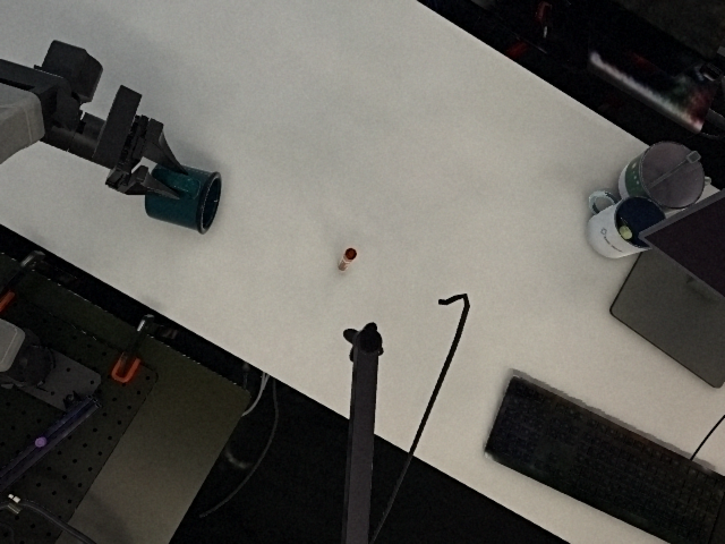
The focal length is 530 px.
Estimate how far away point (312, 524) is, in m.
1.659
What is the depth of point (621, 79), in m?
1.192
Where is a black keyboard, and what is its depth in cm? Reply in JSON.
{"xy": [679, 486], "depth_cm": 96.2}
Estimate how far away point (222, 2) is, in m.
0.977
